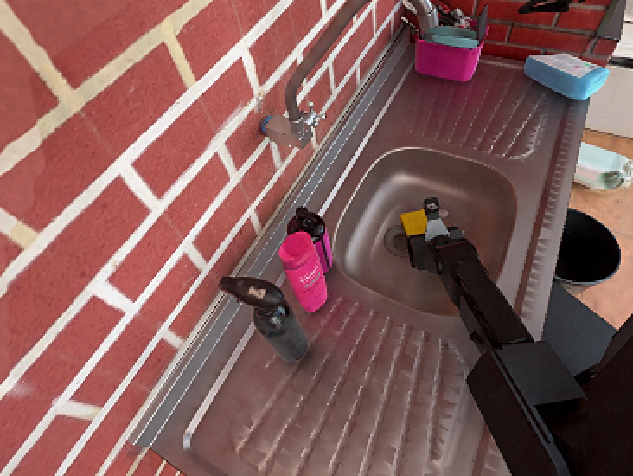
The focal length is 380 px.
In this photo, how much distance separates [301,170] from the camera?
0.832m

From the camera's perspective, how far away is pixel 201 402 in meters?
0.682

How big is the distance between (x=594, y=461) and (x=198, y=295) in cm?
55.1

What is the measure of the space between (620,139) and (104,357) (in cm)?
231.4

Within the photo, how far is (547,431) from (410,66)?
96.6cm

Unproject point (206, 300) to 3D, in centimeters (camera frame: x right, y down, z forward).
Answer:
(-19.1, 10.4, 68.3)

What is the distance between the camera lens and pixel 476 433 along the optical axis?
0.608 metres

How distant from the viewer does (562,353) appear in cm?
117.6

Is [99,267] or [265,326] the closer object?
[99,267]

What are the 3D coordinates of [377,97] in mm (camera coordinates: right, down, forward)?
(170, -391, 1017)

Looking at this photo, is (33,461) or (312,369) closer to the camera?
(33,461)

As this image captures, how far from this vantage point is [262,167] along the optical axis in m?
0.682

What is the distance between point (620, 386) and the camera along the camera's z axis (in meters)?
0.345

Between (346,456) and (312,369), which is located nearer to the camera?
(346,456)

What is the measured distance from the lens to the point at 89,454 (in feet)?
1.834

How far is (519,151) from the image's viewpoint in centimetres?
86.5

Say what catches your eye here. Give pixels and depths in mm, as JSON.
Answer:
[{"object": "tap spout", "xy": [313, 56], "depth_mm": 480}, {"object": "pink shampoo bottle", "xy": [301, 262], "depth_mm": 578}, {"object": "black spray bottle", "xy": [291, 336], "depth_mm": 593}, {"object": "pink caddy", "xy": [438, 59], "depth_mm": 983}]

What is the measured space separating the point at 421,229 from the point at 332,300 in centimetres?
27.1
